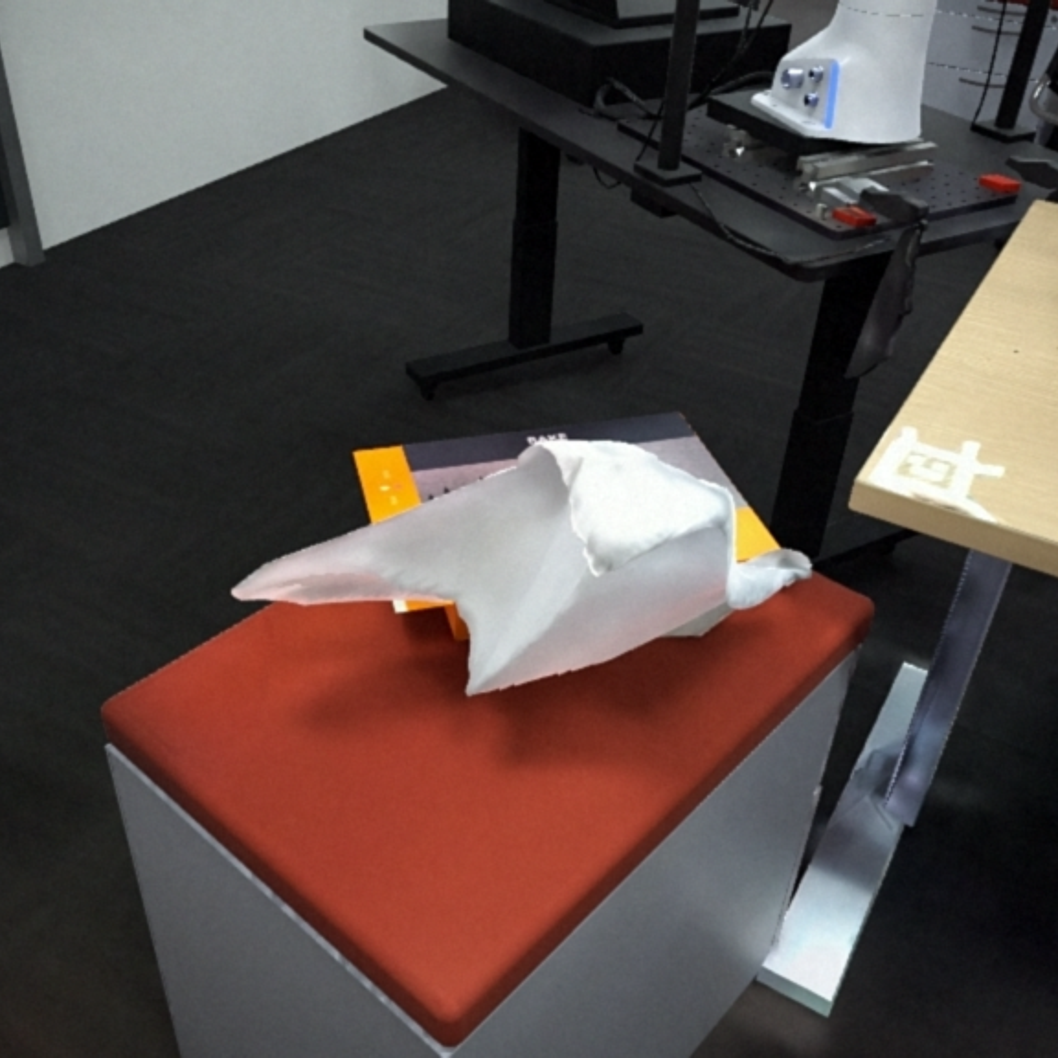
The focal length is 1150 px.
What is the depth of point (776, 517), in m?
1.836
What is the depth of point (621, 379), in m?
2.536
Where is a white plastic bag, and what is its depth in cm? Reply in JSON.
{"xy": [607, 577], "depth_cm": 75.2}
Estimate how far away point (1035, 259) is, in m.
1.230
